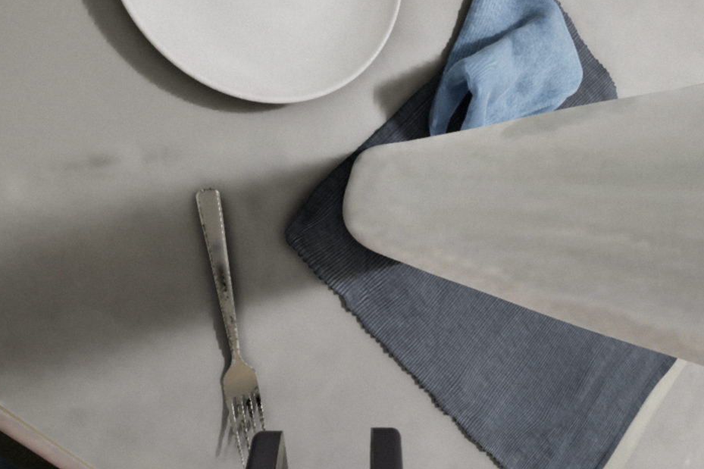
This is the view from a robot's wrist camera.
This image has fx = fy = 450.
[request] how far away is the silver fork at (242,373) from the camera in this shot
Answer in a sentence.
[reply] The camera is separated from the silver fork by 334 millimetres.
[request] how far away is the white paper towel roll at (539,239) from the camera in this shot
Answer in a sentence.
[reply] The camera is separated from the white paper towel roll by 153 millimetres.
[request] how far away is the blue cloth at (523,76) from the camera in this shot
Answer in a sentence.
[reply] The camera is separated from the blue cloth by 362 millimetres.
[request] how far away is the point at (213,212) from the camera in this shot
Answer in a sentence.
[reply] The camera is separated from the point at (213,212) by 317 millimetres.
[request] how far away is the point at (109,44) from the camera in this shot
Answer in a sentence.
[reply] The camera is separated from the point at (109,44) by 292 millimetres.
[request] Would you say the silver fork is left or right of the gripper? Answer in a sentence.
[reply] The side of the gripper that the silver fork is on is the left.
[request] In the image from the wrist camera, what shift lines the gripper up on the blue cloth? Answer in a sentence.
[reply] To face the blue cloth head-on, the hand should translate 140 millimetres right and 24 millimetres up.
[request] Is the white paper towel roll left or right of the gripper, and by how much? Answer in a sentence.
[reply] The side-to-side move that centers the gripper on the white paper towel roll is 69 millimetres right.
